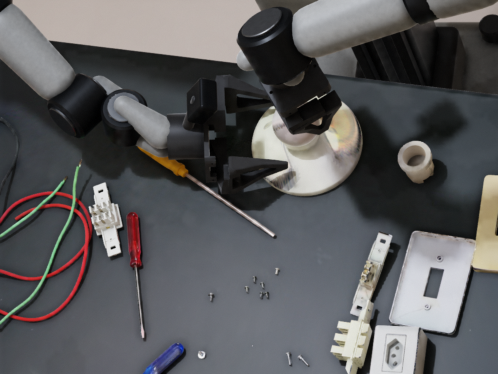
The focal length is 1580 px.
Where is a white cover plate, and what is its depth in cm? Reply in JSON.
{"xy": [451, 289], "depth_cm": 185.2}
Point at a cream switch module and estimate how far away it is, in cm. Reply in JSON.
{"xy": [350, 347], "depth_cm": 182.7}
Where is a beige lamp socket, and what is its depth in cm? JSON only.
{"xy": [417, 155], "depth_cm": 191.9}
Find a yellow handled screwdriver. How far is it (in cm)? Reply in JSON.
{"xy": [172, 166], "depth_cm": 201.6}
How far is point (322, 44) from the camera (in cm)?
158.1
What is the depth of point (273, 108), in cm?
200.9
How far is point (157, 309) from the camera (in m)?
1.96
